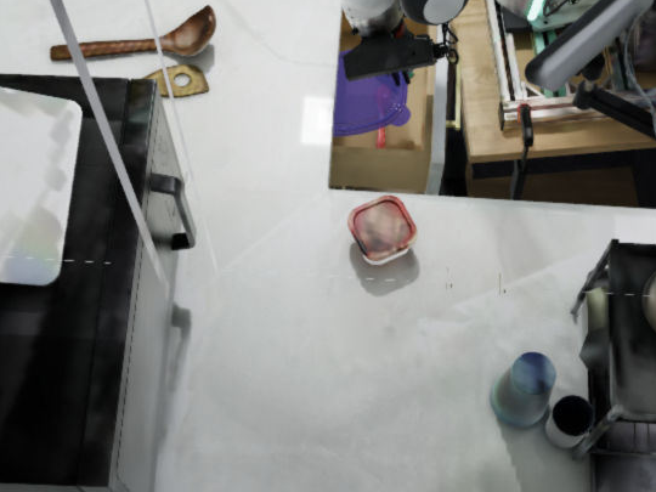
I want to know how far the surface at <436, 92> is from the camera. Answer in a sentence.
The surface at <436, 92> sits about 1.88 m away.
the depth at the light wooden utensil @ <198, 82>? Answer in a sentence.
I'd say 1.84 m.
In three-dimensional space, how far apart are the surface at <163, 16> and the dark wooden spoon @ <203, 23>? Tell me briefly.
Best guess: 0.08 m.
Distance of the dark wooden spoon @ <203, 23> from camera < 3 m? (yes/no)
yes
